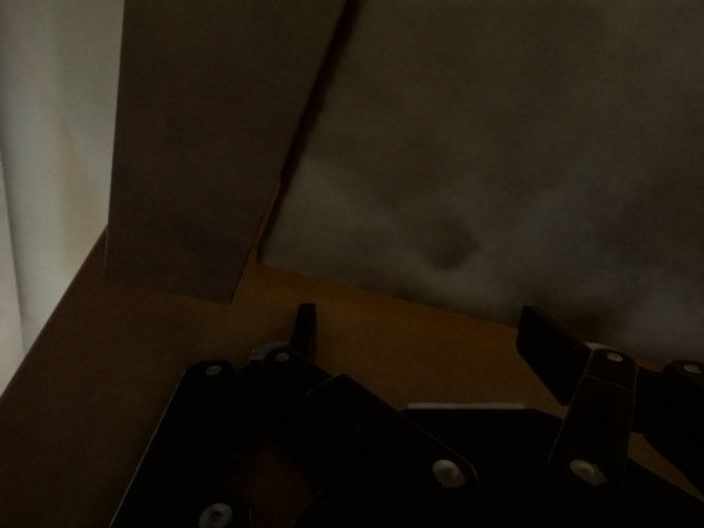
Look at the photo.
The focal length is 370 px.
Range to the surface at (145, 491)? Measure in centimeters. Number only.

7

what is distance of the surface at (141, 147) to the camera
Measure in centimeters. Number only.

11

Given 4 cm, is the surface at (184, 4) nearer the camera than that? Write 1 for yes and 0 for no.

0

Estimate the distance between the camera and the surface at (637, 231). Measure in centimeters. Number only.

16

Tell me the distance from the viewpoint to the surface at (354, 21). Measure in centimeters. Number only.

10

